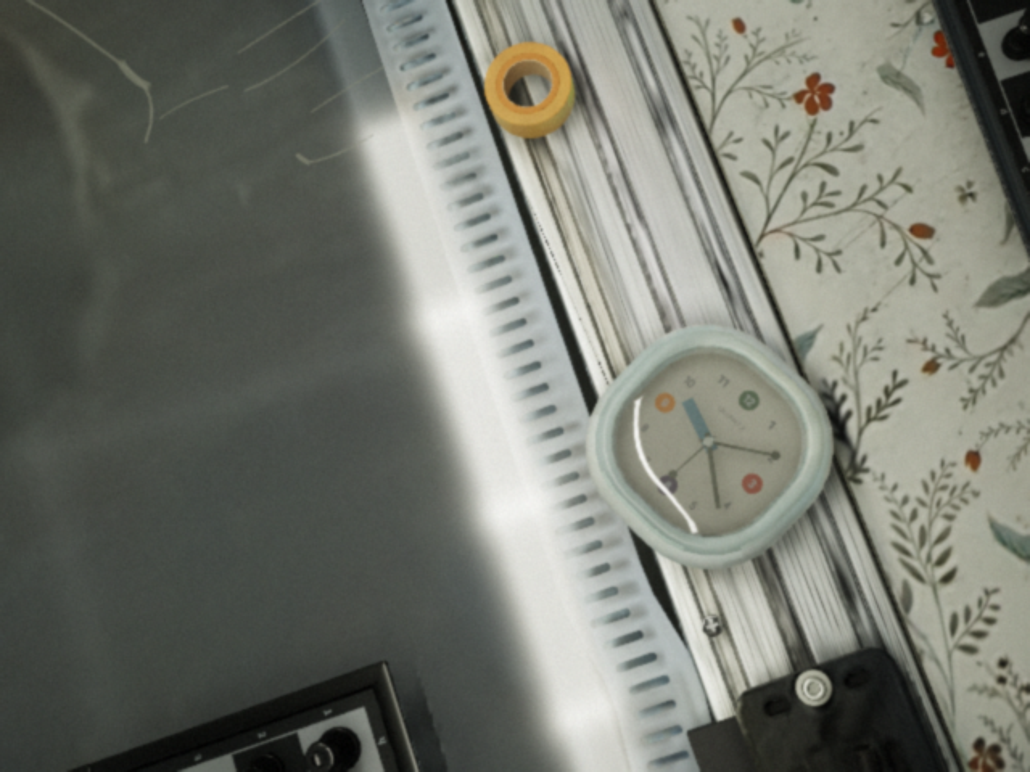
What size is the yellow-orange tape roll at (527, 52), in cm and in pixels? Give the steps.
Physical span ~ 4.4 cm
Edges: (514, 45), (545, 135)
Span in pixels = sqrt((545 - 514)**2 + (135 - 45)**2) = 95 px
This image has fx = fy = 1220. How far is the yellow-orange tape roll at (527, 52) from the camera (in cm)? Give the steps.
Depth = focal length * physical span / span in pixels = 1220 * 4.4 / 95 = 56.5 cm
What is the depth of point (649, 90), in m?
0.587
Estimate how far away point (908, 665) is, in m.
0.523
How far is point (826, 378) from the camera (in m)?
0.545
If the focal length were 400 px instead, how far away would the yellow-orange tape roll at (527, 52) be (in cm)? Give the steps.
Depth = focal length * physical span / span in pixels = 400 * 4.4 / 95 = 18.5 cm
